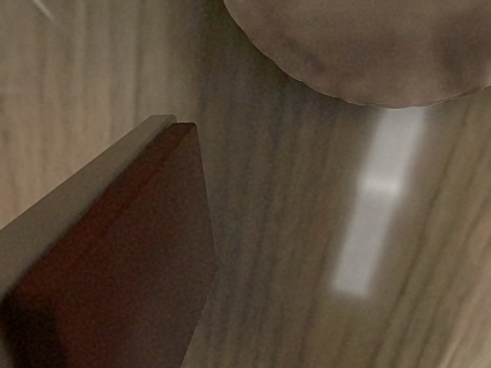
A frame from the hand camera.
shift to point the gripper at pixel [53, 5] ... left 0.064 m, up 0.020 m
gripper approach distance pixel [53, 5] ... 0.051 m
